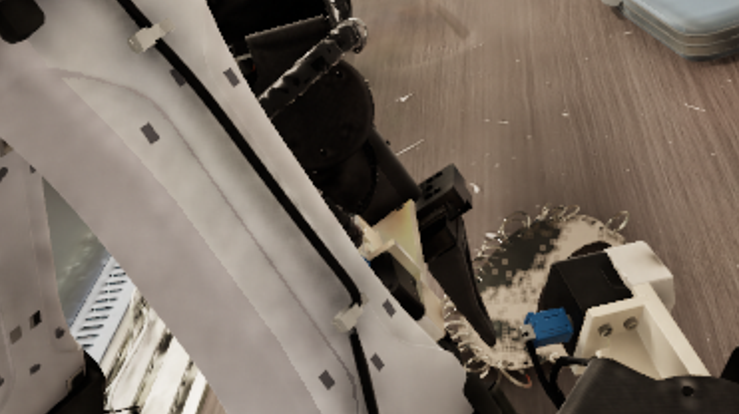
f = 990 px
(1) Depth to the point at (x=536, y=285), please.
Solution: Its depth is about 684 millimetres.
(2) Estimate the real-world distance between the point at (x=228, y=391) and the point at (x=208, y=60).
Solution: The distance is about 102 millimetres.
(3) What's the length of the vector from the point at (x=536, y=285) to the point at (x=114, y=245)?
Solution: Around 427 millimetres, point to point.
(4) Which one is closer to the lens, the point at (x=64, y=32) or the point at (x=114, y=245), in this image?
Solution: Going with the point at (x=64, y=32).
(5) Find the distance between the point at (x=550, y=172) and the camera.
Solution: Estimated at 823 millimetres.
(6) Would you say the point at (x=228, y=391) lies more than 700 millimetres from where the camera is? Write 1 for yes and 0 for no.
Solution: 0
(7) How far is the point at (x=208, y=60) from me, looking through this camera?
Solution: I'd say 291 millimetres.
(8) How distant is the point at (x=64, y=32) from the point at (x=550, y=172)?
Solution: Looks like 606 millimetres.
